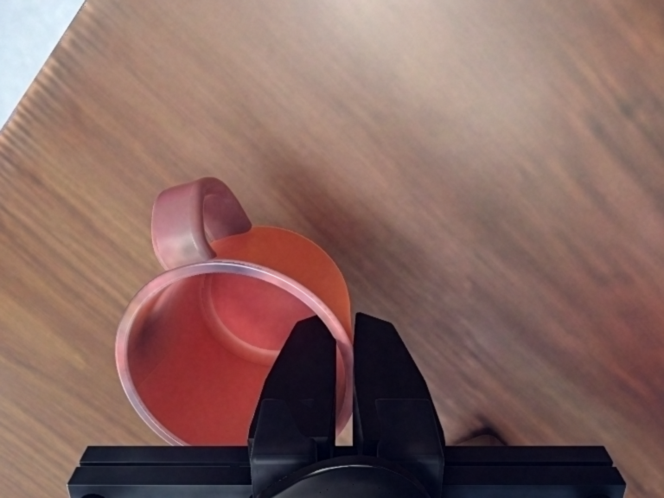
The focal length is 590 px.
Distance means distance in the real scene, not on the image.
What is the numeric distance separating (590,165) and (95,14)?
16.3 centimetres

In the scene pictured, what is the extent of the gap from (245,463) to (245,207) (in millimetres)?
112

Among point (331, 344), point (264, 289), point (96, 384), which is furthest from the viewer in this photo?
point (96, 384)

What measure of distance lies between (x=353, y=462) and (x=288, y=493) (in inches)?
0.46

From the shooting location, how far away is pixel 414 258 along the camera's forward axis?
206 mm

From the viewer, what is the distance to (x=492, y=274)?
20.5 cm

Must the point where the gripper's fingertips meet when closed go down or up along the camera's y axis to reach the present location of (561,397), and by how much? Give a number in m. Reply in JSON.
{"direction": "down", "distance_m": 0.030}

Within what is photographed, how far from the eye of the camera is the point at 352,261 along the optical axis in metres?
0.210

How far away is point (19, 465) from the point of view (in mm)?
279

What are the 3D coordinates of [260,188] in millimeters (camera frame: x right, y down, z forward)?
(-25, -21, 203)

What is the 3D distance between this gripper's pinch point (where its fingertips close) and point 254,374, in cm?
3.9

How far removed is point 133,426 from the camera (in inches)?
10.16

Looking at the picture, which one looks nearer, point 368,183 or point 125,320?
point 125,320

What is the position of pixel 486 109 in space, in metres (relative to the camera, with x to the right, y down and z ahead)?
(0.048, -0.043, 0.182)

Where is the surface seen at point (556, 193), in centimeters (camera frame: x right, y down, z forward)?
(7.2, -1.8, 19.0)

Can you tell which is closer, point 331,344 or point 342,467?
point 342,467

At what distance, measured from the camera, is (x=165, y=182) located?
20.7 cm

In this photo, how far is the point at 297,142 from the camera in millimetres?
194

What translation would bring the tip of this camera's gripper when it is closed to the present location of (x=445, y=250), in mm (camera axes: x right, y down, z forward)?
(37, -25, 52)

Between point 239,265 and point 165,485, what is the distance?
0.151 feet

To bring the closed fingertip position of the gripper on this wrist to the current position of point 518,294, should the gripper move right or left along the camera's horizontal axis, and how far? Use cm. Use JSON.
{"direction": "right", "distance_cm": 6.3}

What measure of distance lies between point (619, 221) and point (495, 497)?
0.390ft

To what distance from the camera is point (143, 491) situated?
10.5cm

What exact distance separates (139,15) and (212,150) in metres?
0.047

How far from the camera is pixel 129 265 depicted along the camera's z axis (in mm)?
224

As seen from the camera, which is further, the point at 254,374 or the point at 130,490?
the point at 254,374

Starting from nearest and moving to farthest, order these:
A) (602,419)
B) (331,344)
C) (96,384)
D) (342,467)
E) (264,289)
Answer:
(342,467)
(331,344)
(264,289)
(602,419)
(96,384)
